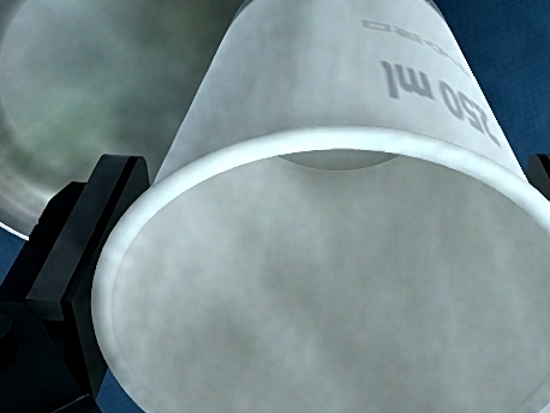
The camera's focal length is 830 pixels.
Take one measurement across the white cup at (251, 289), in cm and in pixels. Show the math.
Real size ≈ 7.1 cm
Opposite edges: (111, 373), (505, 137)
Apparent size = √((505 - 111)² + (373 - 137)²) = 459 px
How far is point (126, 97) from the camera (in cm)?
28.7
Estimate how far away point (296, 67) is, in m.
0.129
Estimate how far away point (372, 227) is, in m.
0.186
